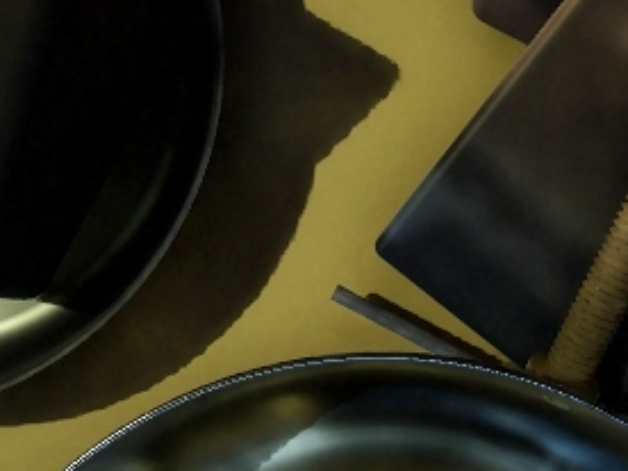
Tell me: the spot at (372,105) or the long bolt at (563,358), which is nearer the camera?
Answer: The long bolt at (563,358).
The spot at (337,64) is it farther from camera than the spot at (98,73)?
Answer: Yes.
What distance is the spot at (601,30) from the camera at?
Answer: About 9.5 cm.
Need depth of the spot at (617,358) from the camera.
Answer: About 10.7 cm.
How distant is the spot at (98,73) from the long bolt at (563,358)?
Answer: About 7.4 cm.
